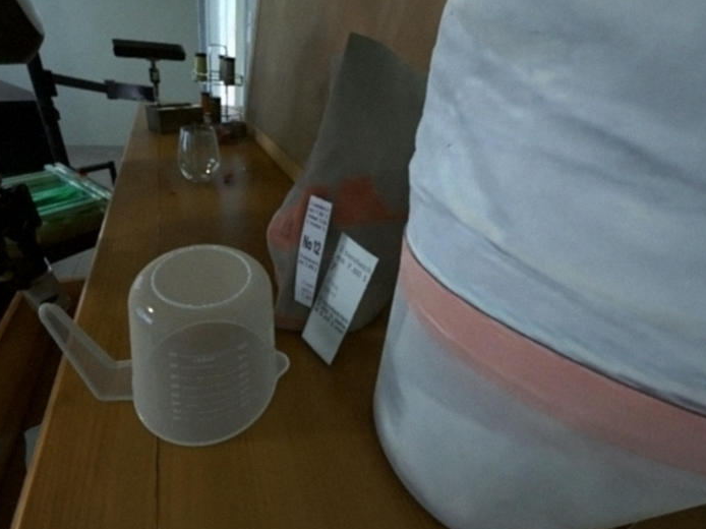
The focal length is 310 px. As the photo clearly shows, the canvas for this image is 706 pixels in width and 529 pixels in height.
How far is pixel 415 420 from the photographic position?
22.3 centimetres

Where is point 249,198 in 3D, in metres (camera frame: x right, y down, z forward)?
(-0.227, -0.144, 0.593)

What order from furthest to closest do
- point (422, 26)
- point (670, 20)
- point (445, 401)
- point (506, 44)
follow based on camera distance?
point (422, 26), point (445, 401), point (506, 44), point (670, 20)

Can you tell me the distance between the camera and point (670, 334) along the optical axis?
0.109m

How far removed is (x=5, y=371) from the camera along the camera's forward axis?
352 mm

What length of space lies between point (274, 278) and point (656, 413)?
1.187ft

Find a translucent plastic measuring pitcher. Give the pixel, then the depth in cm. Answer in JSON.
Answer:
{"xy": [193, 347], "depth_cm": 18.7}

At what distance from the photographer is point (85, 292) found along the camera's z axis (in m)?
0.311

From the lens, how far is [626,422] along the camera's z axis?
13.5cm

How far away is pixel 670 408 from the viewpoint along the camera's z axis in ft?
0.406

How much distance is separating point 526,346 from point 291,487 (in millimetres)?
204

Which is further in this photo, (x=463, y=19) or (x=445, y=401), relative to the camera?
(x=445, y=401)

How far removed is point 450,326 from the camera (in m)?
0.163

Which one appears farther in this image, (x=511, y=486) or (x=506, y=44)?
(x=511, y=486)

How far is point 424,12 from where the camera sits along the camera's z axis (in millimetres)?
370

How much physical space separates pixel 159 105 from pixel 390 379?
0.923 m

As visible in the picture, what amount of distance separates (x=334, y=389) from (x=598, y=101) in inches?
11.39

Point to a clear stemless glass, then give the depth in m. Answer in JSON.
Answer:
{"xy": [203, 153], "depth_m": 0.557}

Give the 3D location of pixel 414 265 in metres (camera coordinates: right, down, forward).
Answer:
(0.029, -0.003, 0.178)
